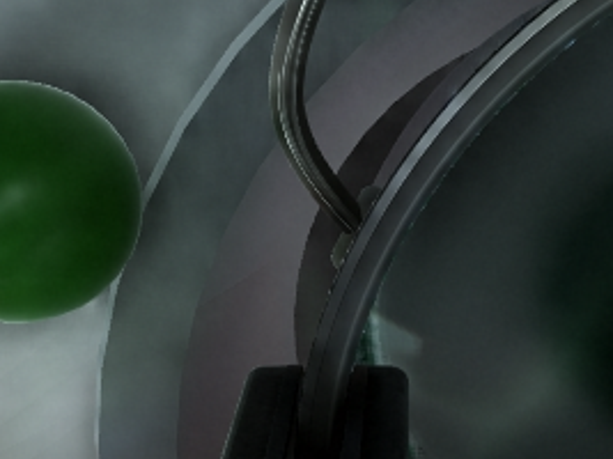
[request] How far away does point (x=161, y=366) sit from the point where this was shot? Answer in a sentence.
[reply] From where the picture was taken, point (x=161, y=366) is about 0.131 m away.
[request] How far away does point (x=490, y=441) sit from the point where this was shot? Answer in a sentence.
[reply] From where the picture was taken, point (x=490, y=441) is about 0.159 m away.
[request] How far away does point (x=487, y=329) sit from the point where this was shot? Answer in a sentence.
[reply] From where the picture was taken, point (x=487, y=329) is about 0.153 m away.
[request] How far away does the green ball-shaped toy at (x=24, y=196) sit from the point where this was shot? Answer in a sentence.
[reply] From where the picture was taken, the green ball-shaped toy at (x=24, y=196) is about 0.107 m away.
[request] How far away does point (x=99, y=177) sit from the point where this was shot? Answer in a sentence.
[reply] From where the picture was taken, point (x=99, y=177) is about 0.112 m away.
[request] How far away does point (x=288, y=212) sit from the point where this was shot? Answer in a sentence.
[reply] From where the picture was taken, point (x=288, y=212) is about 0.158 m away.
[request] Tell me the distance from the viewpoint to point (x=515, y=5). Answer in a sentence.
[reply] Relative to the camera, point (x=515, y=5) sits at a depth of 0.157 m.
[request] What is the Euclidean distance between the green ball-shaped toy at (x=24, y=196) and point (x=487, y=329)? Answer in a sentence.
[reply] The actual distance between the green ball-shaped toy at (x=24, y=196) and point (x=487, y=329) is close to 0.076 m.
